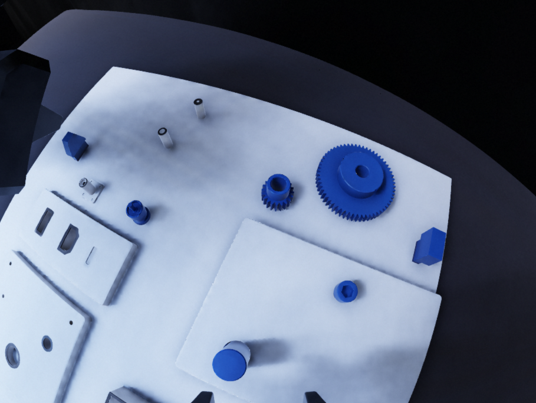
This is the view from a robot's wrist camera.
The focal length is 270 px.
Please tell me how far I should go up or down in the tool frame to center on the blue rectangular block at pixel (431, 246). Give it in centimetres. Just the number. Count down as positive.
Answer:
-3.2
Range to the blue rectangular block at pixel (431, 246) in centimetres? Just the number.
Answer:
15.6
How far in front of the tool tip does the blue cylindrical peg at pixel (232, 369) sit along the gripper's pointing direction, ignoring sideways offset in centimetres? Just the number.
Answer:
2.8
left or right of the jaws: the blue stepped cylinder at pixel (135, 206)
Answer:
left
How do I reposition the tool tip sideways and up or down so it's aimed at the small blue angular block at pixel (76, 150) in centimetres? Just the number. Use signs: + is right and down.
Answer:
[-16.5, -10.0]
